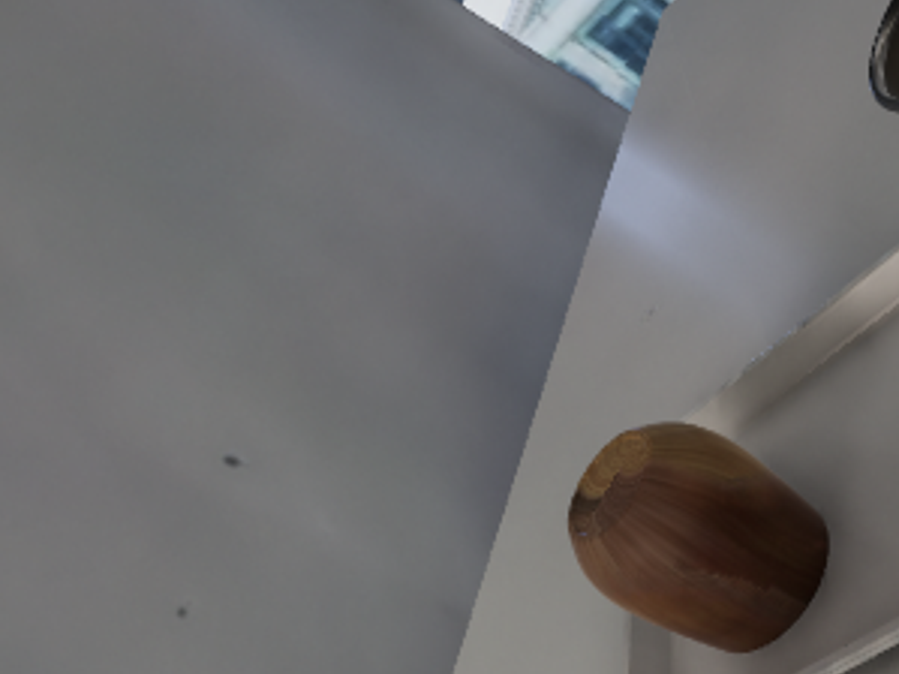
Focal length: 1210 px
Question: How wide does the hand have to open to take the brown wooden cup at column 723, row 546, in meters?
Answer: About 0.095m, judging by the image.

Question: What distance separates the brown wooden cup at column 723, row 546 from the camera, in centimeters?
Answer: Depth: 42.8cm.

